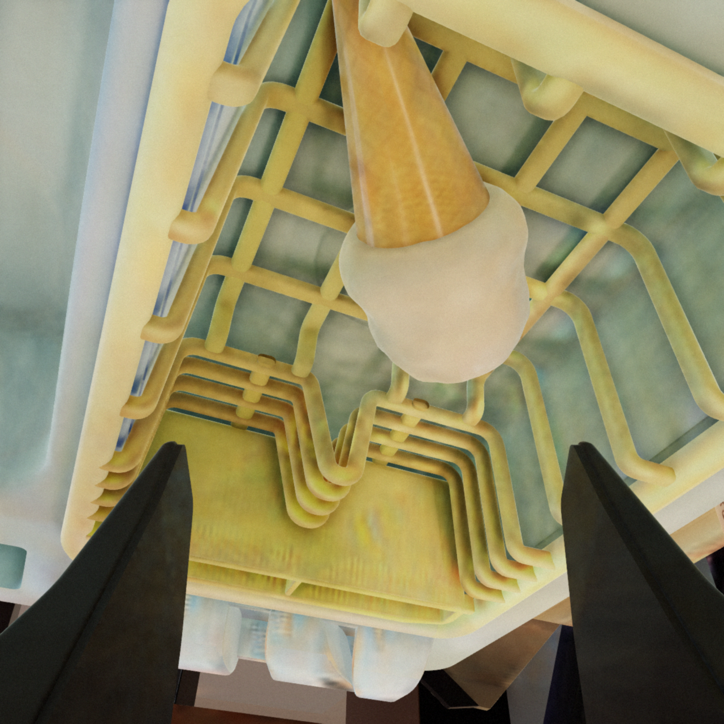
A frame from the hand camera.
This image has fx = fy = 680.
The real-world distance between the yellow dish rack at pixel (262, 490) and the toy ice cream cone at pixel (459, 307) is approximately 10 cm.
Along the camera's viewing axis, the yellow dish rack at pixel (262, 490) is 20 cm out.
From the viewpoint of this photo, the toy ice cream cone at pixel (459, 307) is 14 cm away.
